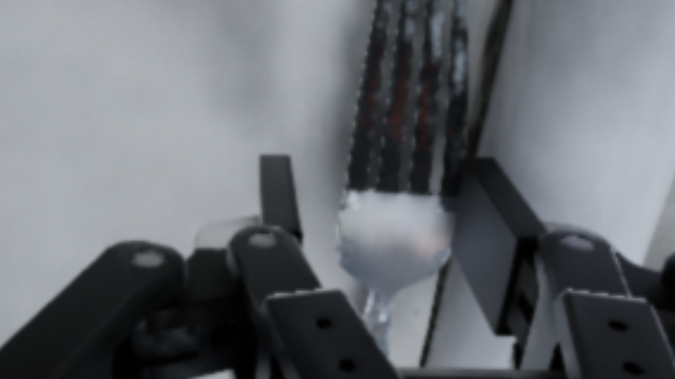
A string stretched from the spot at (468, 339) to the silver fork at (380, 249) would measure 3.6 centimeters.
The distance from the spot at (308, 346) to the spot at (165, 96) is 10.4 centimeters.
The spot at (213, 151) has a depth from the camera of 18.7 centimeters.
The 3D distance between the spot at (537, 191) and the spot at (213, 151) comes to 7.4 centimeters.
